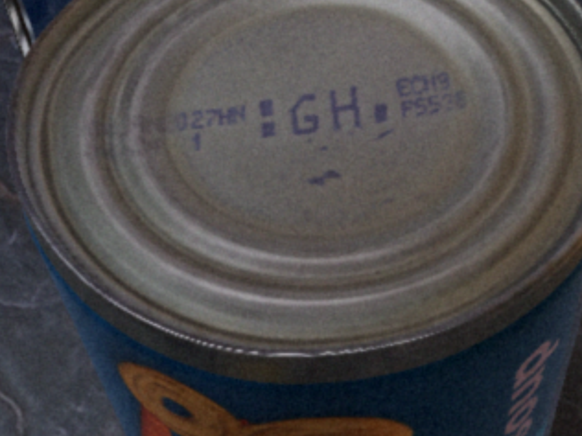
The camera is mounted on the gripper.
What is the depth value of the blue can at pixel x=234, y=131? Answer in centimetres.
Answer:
Approximately 14.9cm
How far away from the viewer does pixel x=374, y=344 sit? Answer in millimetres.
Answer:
Approximately 122mm
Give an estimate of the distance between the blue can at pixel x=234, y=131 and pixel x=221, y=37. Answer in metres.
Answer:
Approximately 0.018m
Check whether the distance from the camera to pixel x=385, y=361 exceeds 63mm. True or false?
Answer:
True
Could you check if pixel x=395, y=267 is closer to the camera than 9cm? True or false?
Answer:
False
